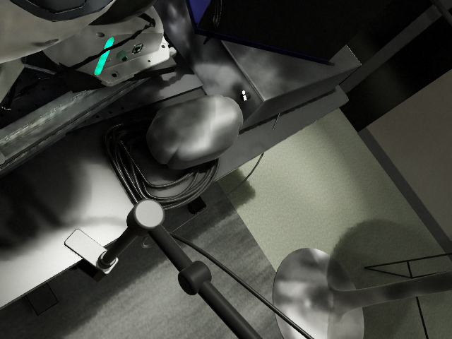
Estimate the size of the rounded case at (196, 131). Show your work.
Actual span: about 16.9 cm
Edges: (147, 145), (242, 119)
Span in the image = sqrt((242 - 147)^2 + (145 - 119)^2) = 98 px
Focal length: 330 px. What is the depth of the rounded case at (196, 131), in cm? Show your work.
Distance from the camera = focal length * actual span / span in the image = 330 * 16.9 / 98 = 56.9 cm
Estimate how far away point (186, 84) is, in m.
0.707
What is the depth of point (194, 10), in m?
0.628
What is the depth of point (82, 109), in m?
0.518
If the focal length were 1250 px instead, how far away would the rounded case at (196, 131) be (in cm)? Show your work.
Distance from the camera = focal length * actual span / span in the image = 1250 * 16.9 / 98 = 215.6 cm
